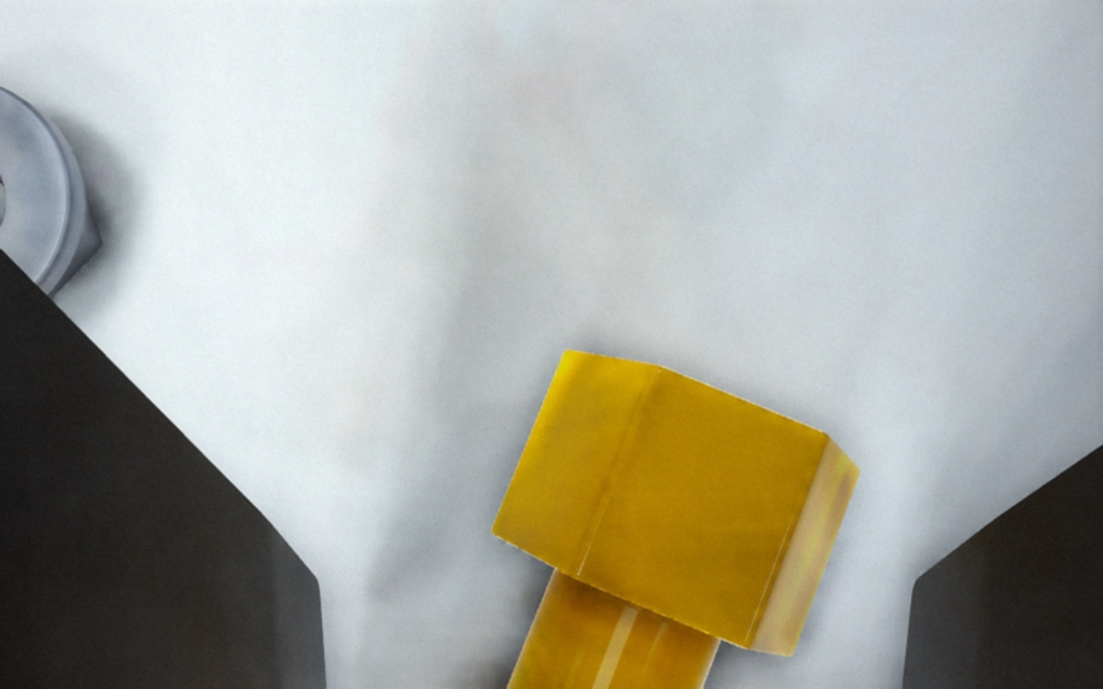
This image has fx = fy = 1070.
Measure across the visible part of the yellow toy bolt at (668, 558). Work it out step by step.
Actual size: about 2.8 cm
Edges: (504, 497), (809, 610)
Apparent size = sqrt((809 - 504)^2 + (610 - 497)^2) = 325 px
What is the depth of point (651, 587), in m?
0.081
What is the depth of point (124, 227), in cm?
10.9
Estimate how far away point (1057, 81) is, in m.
0.111
